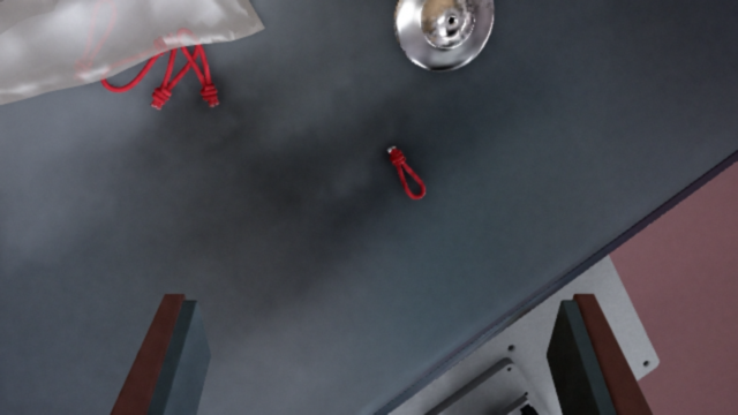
Q1. depth of point 226,54
(in centimeters)
A1. ~29.1 centimetres

Q2. Ranking point 536,32 and point 474,277 by distance from the camera, which comes out farther?
A2. point 474,277

Q3. Can you tell how far point 272,203 is from the camera in centimeters?
A3. ~32.6 centimetres

Q4. How far is point 581,200 from me, looking through this camera in centimeters?
A4. ~38.0 centimetres

Q5. From this vantage point, how far off is point 443,214 in centimeters?
A5. ~35.7 centimetres

